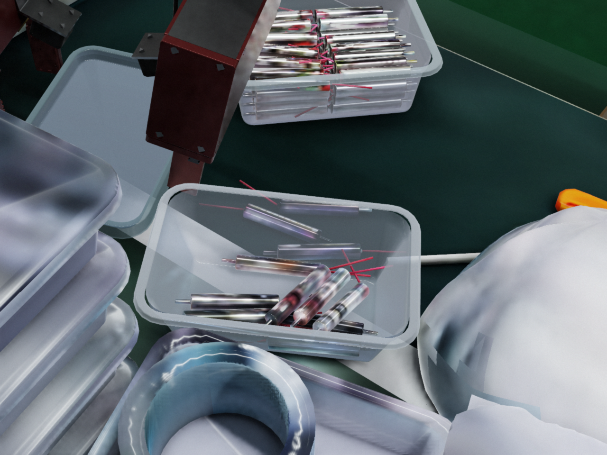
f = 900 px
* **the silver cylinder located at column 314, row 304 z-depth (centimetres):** 60.1
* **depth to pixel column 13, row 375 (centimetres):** 39.9
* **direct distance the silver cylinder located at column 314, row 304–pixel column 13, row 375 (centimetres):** 24.3
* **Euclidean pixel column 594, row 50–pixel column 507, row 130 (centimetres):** 142.9
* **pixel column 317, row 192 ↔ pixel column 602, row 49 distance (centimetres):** 157.3
